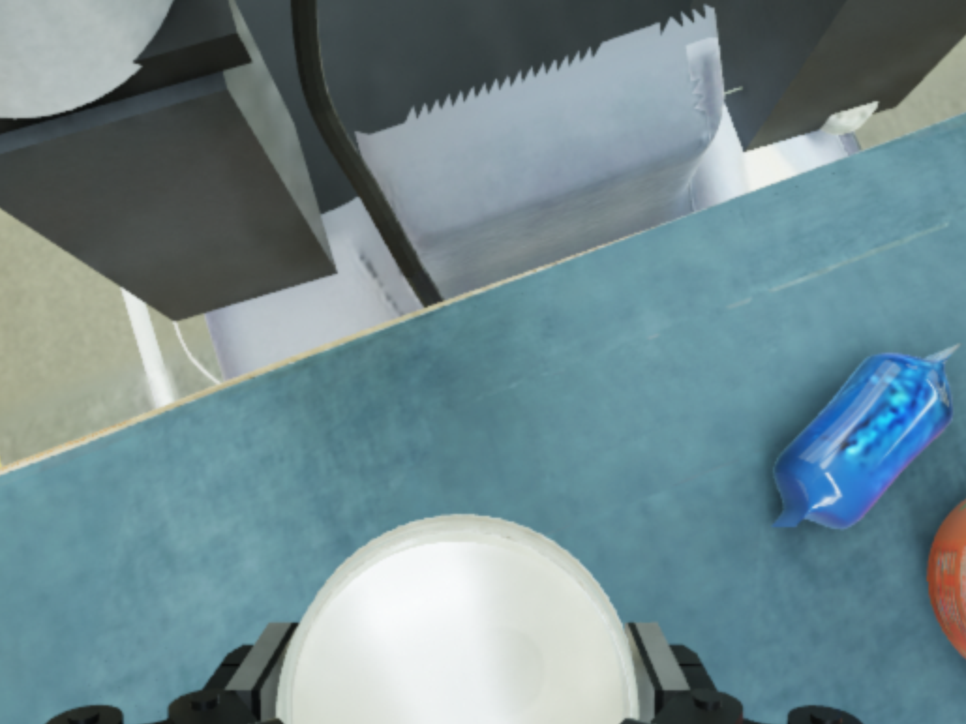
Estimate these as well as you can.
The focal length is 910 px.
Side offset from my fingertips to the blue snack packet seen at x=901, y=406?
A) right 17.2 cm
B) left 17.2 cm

A

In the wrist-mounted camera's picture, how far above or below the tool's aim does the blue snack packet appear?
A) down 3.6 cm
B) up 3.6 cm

B

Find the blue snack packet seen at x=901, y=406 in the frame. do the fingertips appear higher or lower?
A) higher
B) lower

B

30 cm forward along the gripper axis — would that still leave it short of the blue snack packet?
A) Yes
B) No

B

